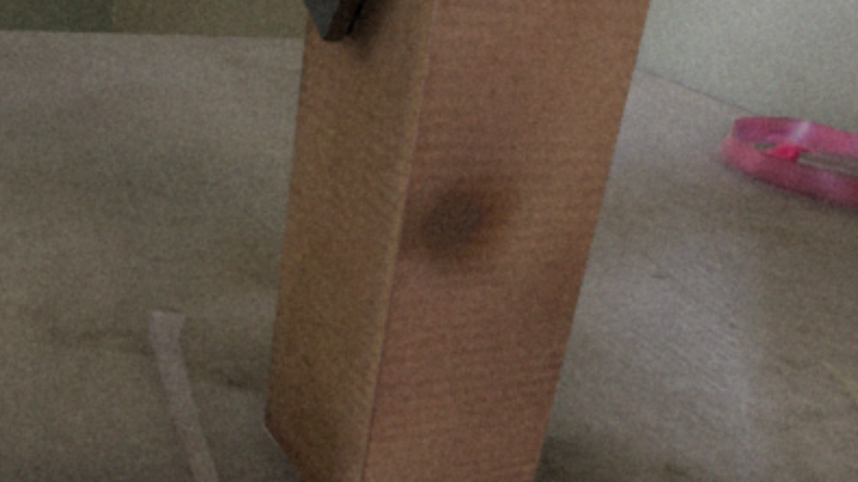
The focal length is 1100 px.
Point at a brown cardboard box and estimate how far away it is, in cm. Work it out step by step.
Position in the image: (385, 404)
Endpoints: (291, 159), (597, 222)
Size in the image = √((597 - 291)² + (222 - 159)²) = 312 px
True size ≈ 7.7 cm
Distance = focal length × true size / size in the image = 1100 × 7.7 / 312 = 27.1 cm
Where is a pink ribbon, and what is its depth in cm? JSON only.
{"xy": [839, 146], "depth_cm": 72.3}
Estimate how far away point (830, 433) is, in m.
0.38
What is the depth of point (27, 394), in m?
0.31
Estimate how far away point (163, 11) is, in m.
1.59
